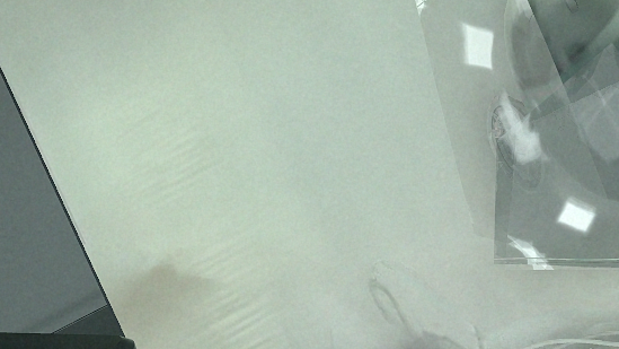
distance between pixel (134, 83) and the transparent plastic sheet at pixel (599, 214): 264 millimeters
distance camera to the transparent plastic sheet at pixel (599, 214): 375 millimeters
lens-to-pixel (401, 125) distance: 433 millimeters
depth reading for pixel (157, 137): 463 millimeters
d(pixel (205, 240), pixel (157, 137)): 65 millimeters
